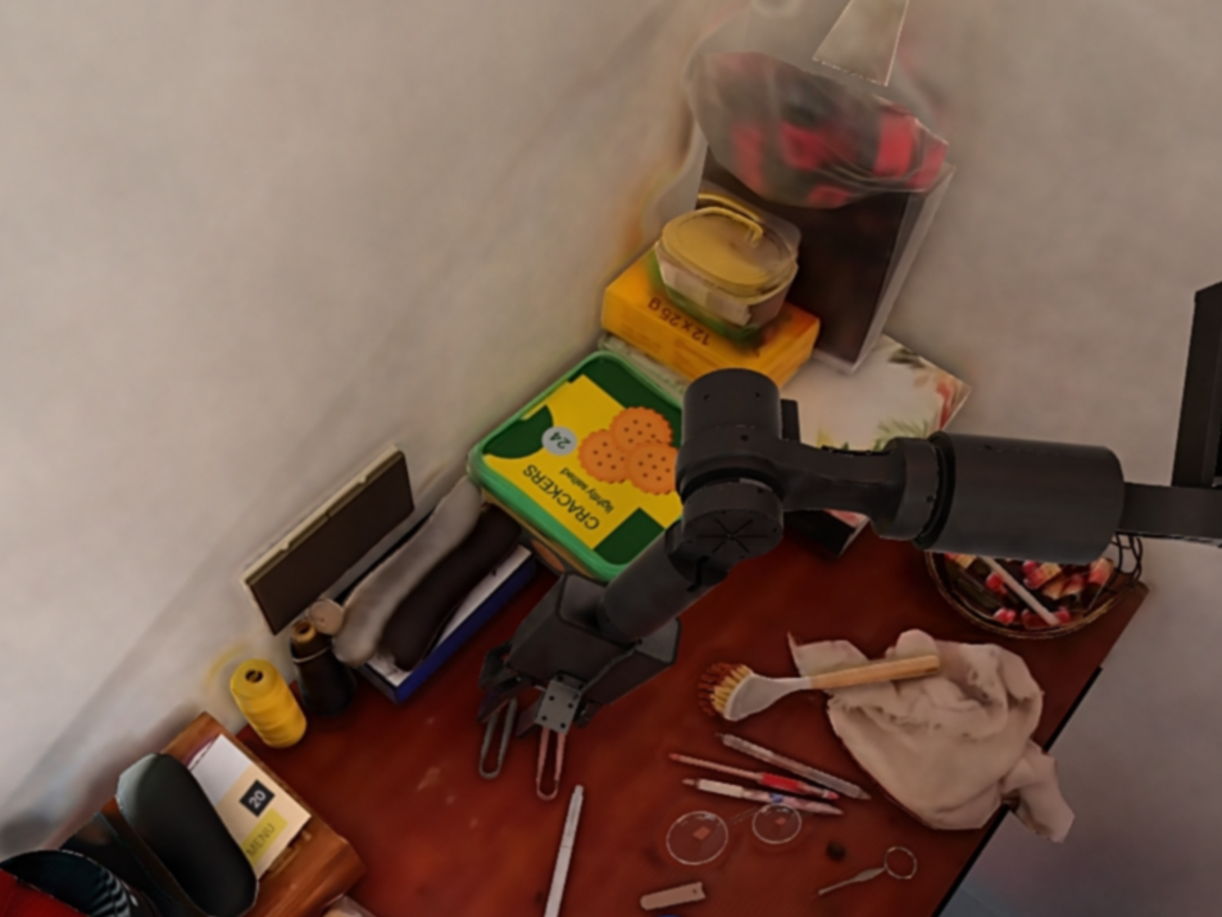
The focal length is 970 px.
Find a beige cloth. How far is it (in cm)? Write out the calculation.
Position in the image: (981, 695)
Edges: (920, 820), (940, 640)
Size in the image = sqrt((940 - 920)**2 + (820 - 640)**2) = 181 px
Physical size ~ 16.5 cm
Depth = focal length * physical size / size in the image = 970 * 16.5 / 181 = 88.4 cm
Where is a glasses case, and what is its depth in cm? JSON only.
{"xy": [158, 823], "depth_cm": 70.8}
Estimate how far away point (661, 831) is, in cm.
83.4
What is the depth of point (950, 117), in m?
0.80
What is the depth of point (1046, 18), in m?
0.70
